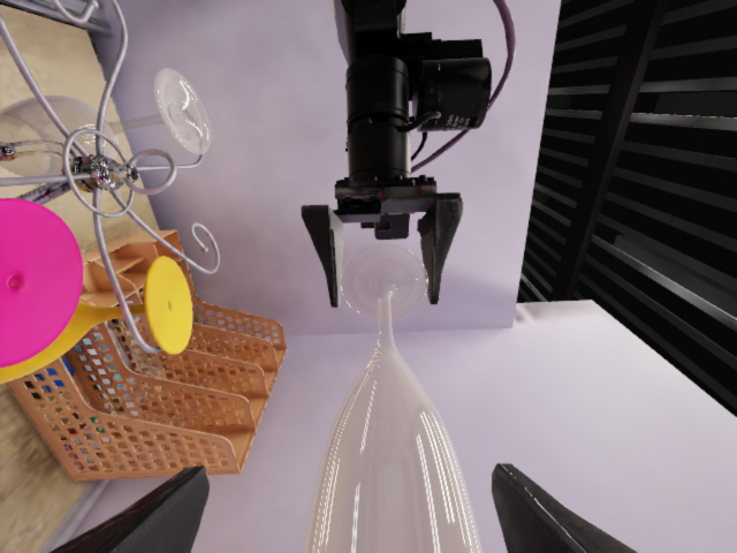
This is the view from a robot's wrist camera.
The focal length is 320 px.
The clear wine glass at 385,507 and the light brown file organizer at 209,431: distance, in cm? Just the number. 62.1
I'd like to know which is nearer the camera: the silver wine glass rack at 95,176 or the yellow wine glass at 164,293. silver wine glass rack
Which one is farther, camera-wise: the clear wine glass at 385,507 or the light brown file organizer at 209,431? light brown file organizer
